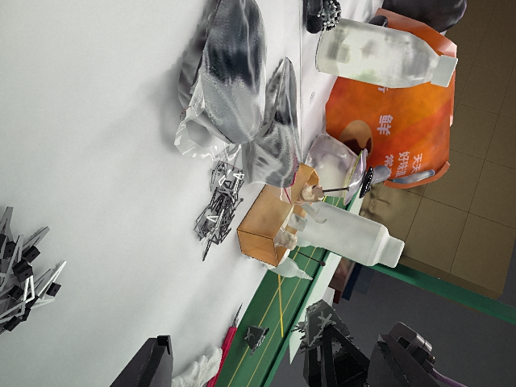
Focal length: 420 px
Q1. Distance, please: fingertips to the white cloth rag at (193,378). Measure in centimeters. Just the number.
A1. 41.6

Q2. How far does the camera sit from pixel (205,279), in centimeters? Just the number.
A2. 44.2

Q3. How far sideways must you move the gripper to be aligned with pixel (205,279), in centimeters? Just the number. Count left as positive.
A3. 5.8

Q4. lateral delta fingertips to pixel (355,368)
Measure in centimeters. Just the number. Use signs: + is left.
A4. -10.1

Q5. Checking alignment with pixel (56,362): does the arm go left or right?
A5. left

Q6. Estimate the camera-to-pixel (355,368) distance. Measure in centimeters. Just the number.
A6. 45.1

